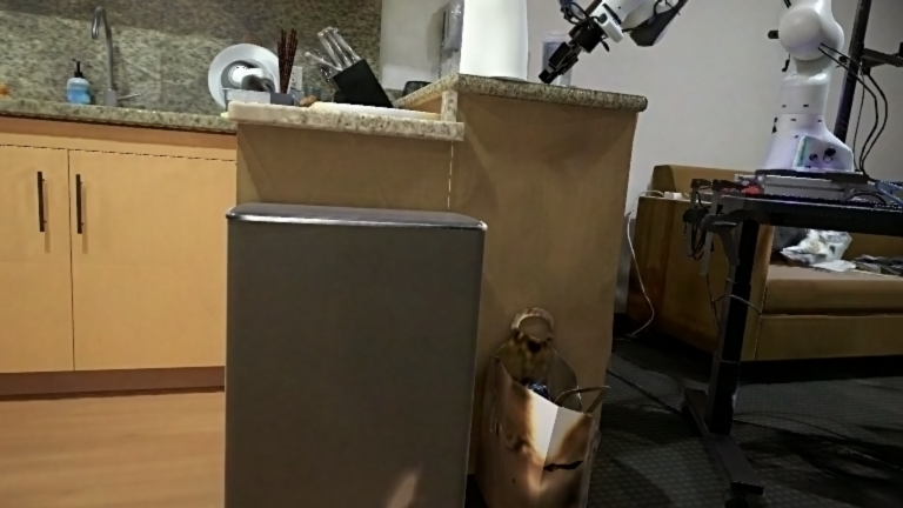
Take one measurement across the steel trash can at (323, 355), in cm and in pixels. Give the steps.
Physical size ≈ 45.2 cm
Edges: (225, 355), (476, 356)
Apparent size = √((476 - 225)² + (356 - 355)²) = 251 px
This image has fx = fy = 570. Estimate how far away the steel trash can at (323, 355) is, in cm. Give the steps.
Distance from the camera = focal length × physical size / apparent size = 570 × 45.2 / 251 = 102.6 cm
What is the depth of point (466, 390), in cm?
109.5
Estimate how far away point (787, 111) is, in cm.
141.7
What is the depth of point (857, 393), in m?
2.239
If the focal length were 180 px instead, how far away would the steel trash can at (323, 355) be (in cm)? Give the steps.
Distance from the camera = focal length × physical size / apparent size = 180 × 45.2 / 251 = 32.4 cm
